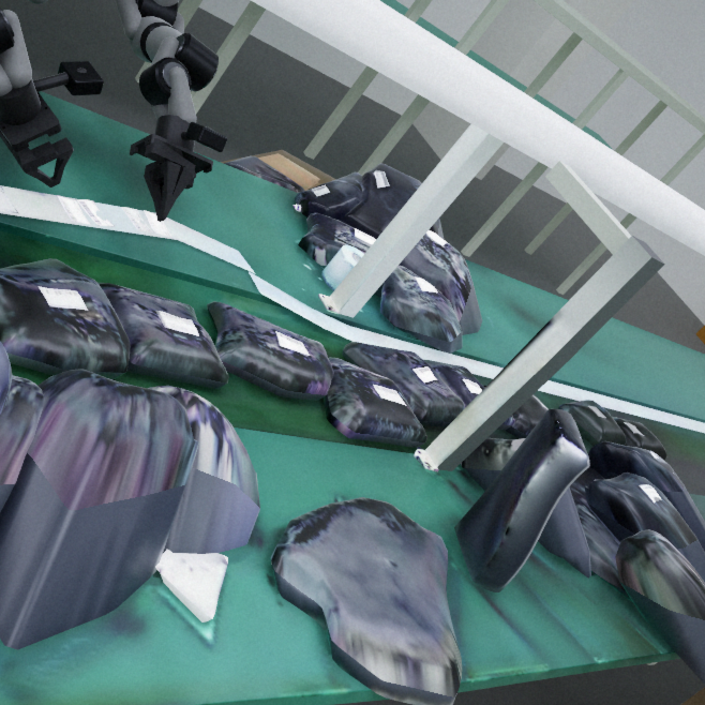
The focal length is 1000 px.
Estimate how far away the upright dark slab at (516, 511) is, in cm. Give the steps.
True size ≈ 25.4 cm
Edge pixels: (469, 571), (579, 432)
Apparent size = √((579 − 469)² + (571 − 432)²) = 177 px
Depth = focal length × true size / apparent size = 1000 × 25.4 / 177 = 143.5 cm
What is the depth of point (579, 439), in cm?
137.1
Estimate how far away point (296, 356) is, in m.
1.494
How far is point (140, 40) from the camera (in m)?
1.566
